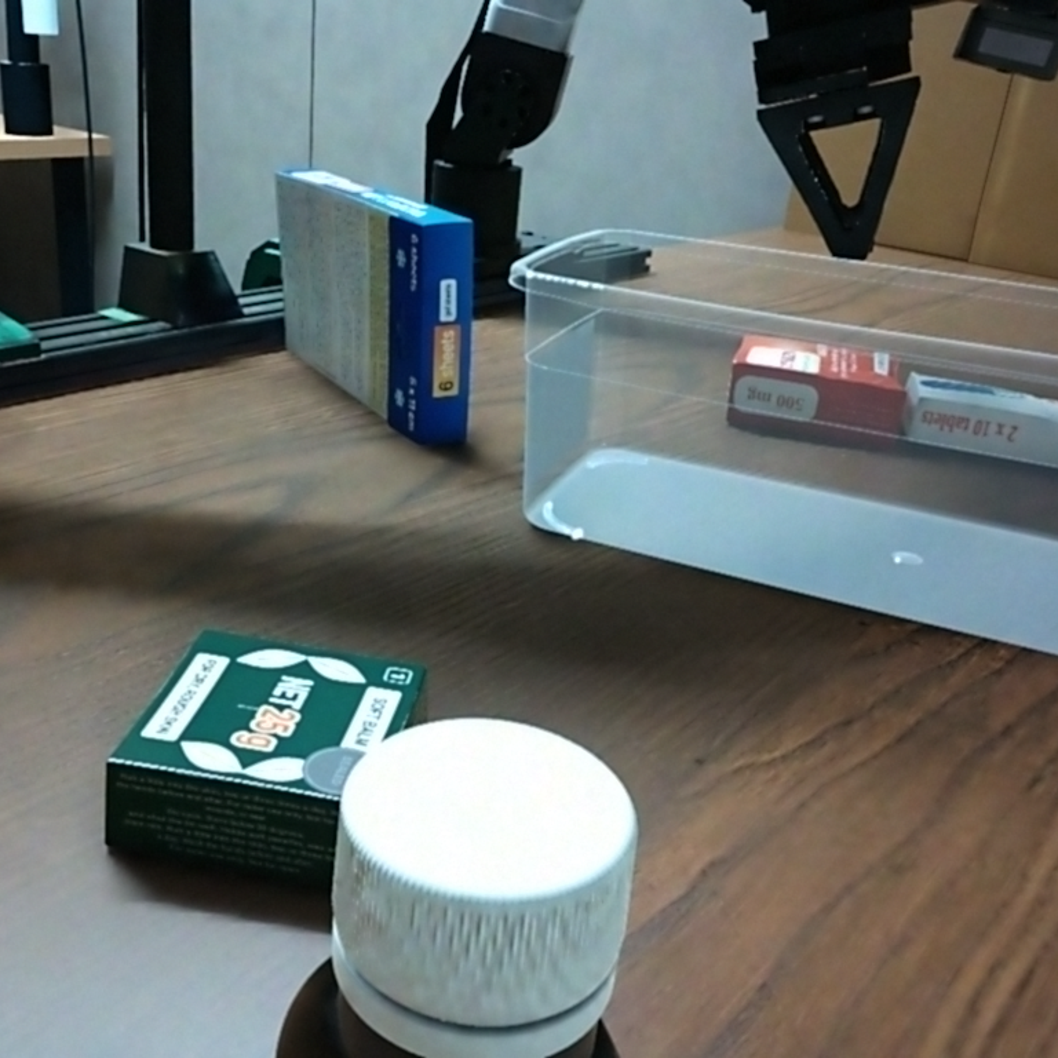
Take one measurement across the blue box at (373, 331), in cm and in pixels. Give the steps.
Actual size: about 10.7 cm
Edge pixels: (373, 187), (373, 410)
Apparent size = 410 - 187 = 223 px
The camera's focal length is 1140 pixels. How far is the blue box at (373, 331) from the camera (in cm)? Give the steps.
Distance from the camera = focal length * actual size / apparent size = 1140 * 10.7 / 223 = 54.7 cm
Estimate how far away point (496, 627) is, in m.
0.377
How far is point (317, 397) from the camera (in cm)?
58.6
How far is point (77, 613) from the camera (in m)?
0.365
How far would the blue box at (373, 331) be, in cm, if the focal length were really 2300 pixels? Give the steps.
Distance from the camera = focal length * actual size / apparent size = 2300 * 10.7 / 223 = 110.4 cm
